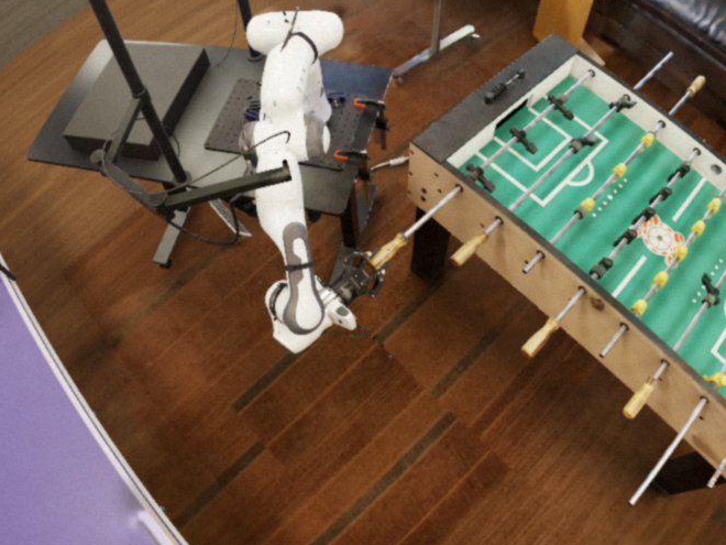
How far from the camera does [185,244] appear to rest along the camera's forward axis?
252.5cm

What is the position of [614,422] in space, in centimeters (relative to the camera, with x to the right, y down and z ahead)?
(99.2, 58.4, 210.1)

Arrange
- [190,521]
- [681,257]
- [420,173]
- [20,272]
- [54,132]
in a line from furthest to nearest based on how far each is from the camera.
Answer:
[20,272] → [190,521] → [54,132] → [420,173] → [681,257]

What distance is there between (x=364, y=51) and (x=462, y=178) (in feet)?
5.681

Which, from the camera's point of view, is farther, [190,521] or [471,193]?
[190,521]

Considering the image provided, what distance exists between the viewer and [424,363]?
2.245 m

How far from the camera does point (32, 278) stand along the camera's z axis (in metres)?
2.490

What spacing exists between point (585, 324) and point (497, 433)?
2.345 ft

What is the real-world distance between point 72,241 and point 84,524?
162.9 cm

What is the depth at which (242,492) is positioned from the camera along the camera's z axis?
2044mm

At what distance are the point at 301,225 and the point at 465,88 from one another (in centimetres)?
190.6

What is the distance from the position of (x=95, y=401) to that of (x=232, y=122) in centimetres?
129.4

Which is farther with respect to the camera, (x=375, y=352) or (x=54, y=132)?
(x=375, y=352)

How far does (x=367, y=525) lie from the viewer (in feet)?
6.485

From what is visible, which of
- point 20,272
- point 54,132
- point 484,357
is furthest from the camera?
point 20,272

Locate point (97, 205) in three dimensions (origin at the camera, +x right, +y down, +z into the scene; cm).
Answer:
(-130.1, -33.9, 265.1)

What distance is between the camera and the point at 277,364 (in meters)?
2.264

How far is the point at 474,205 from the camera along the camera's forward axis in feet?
5.346

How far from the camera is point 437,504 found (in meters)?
2.000

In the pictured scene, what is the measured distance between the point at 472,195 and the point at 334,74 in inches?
26.20

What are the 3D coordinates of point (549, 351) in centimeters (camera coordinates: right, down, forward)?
(74.8, 31.5, 224.4)

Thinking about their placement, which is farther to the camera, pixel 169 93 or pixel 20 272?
pixel 20 272

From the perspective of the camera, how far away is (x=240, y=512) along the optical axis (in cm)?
201.0
